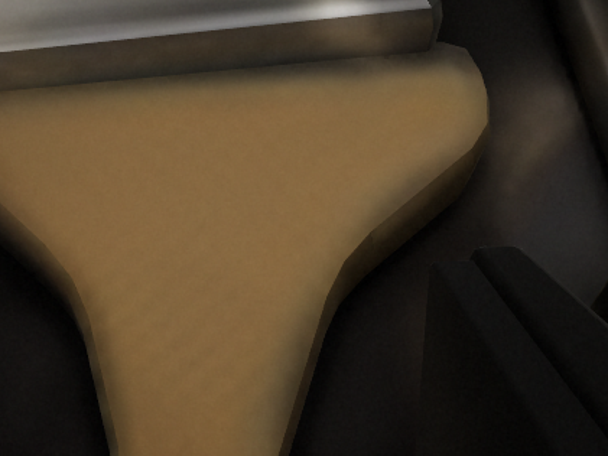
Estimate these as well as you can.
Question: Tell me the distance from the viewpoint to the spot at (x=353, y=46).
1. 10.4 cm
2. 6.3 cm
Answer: 1

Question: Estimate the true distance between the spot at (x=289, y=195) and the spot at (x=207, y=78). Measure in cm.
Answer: 1.7 cm

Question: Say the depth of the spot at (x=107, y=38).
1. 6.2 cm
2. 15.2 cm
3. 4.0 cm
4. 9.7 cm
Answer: 4

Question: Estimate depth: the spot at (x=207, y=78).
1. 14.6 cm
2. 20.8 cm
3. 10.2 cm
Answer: 3

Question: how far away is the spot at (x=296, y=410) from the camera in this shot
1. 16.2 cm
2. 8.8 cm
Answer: 2

